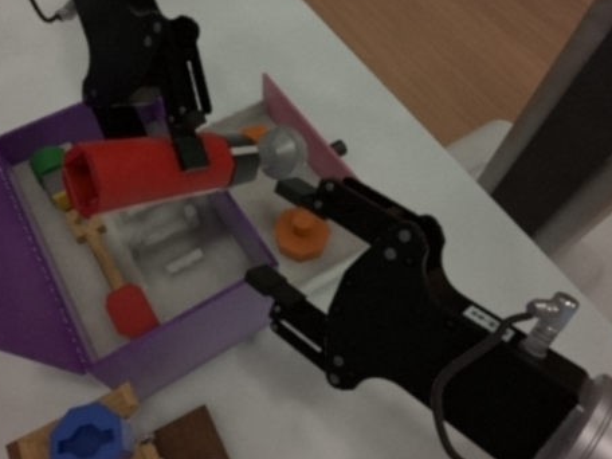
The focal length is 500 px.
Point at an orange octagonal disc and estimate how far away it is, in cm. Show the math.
Position in the image: (310, 243)
Edges: (276, 222), (324, 249)
Apparent span = sqrt((324 - 276)**2 + (249 - 222)**2) = 55 px
Actual span ~ 5.1 cm
Distance = focal length * actual span / apparent span = 500 * 5.1 / 55 = 46.4 cm
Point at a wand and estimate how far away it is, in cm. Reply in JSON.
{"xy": [277, 152], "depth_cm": 34.1}
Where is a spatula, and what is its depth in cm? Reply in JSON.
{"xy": [130, 317], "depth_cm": 34.6}
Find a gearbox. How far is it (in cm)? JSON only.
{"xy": [105, 436], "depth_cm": 24.4}
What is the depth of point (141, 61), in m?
0.26
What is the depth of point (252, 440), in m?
0.40
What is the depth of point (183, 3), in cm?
66.9
